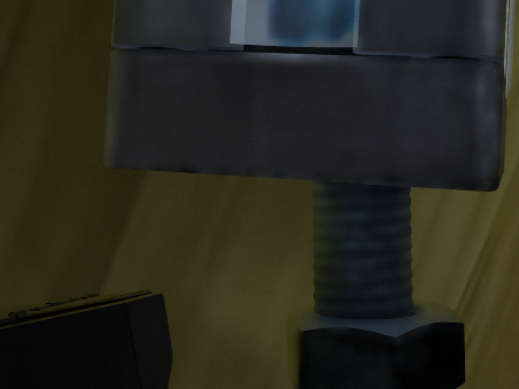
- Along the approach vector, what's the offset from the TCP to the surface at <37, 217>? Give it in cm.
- Close to 8.4 cm.
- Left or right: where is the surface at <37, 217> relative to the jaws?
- It's left for the surface at <37, 217>.
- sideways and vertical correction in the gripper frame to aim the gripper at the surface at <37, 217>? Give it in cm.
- It's 7.8 cm left and 5.9 cm down in the gripper's frame.
